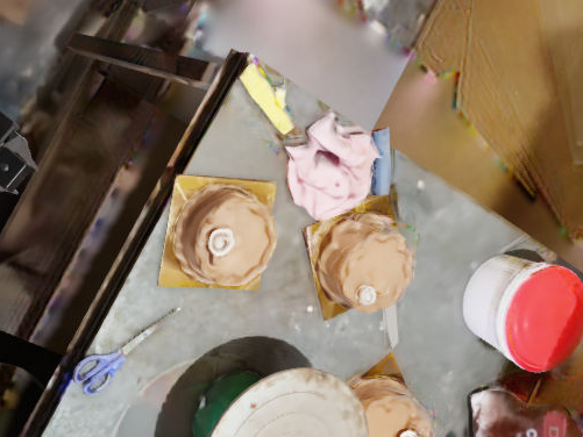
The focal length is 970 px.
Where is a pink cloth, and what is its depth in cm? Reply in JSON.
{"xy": [341, 166], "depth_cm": 148.7}
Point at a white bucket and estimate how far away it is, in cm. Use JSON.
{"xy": [493, 292], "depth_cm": 161.7}
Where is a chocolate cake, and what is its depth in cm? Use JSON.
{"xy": [242, 241], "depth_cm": 137.8}
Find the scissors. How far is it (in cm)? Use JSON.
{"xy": [137, 339], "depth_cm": 139.1}
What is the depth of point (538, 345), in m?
1.609
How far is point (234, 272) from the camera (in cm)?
139.1
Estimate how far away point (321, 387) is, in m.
1.350
